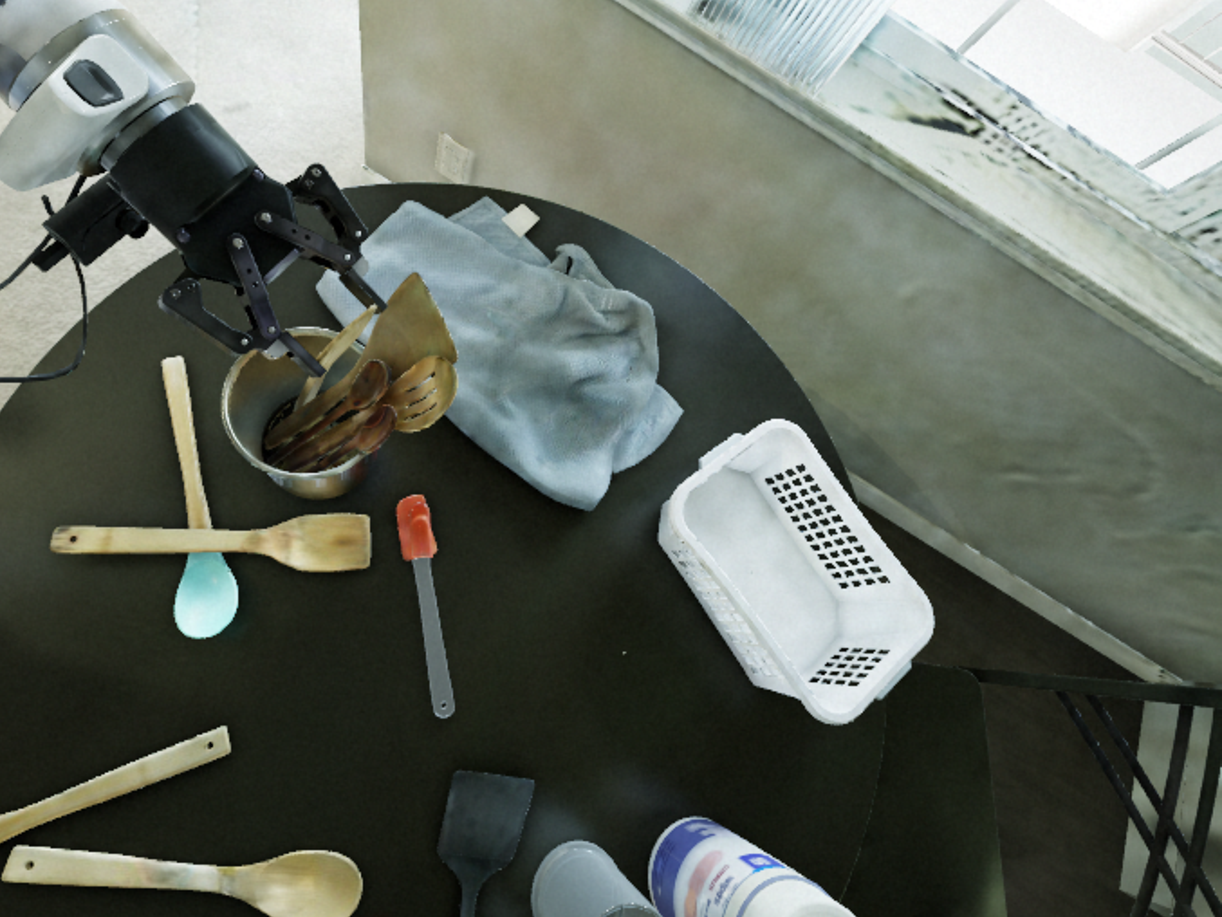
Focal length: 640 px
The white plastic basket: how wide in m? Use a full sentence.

The physical width of the white plastic basket comes out to 0.208 m.

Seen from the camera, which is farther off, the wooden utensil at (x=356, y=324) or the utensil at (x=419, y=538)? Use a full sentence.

Comparing the utensil at (x=419, y=538) and the wooden utensil at (x=356, y=324), the more distant object is the utensil.

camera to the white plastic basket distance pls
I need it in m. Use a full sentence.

From the lens, the white plastic basket is about 0.776 m away.

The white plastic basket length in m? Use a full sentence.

The actual length of the white plastic basket is close to 0.308 m.

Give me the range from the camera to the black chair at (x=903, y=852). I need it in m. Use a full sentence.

The depth of the black chair at (x=903, y=852) is 1.023 m.

